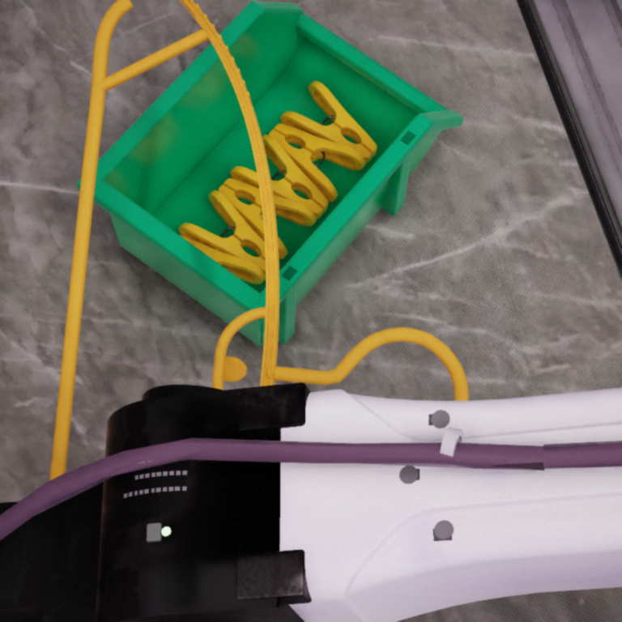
From where the picture was taken, the yellow clip at (351, 129) is about 0.95 meters away.
From where the picture was taken, pixel (204, 335) is about 0.91 meters away.
From where the picture was taken, the yellow hanger at (435, 345) is about 0.75 meters away.
From where the picture was taken, pixel (402, 321) is about 0.91 meters away.
From where the picture was taken, pixel (402, 201) is about 0.93 meters away.
